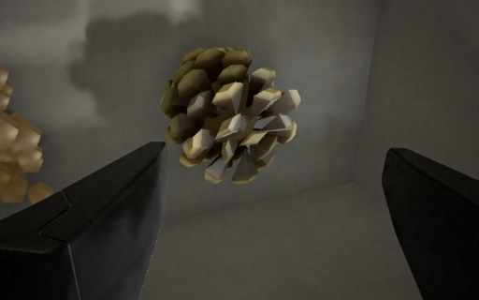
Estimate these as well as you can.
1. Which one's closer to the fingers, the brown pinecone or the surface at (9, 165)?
The brown pinecone.
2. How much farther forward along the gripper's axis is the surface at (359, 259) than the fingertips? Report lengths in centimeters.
3.7 centimeters.
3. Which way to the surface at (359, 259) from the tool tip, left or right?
Right.
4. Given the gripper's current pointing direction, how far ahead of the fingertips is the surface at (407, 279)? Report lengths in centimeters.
2.5 centimeters.
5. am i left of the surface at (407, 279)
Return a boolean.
True
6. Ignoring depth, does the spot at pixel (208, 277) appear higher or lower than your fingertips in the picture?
Lower.
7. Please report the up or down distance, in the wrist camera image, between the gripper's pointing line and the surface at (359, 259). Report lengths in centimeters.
Down by 6.4 centimeters.
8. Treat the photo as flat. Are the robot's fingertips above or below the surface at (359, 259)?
Above.
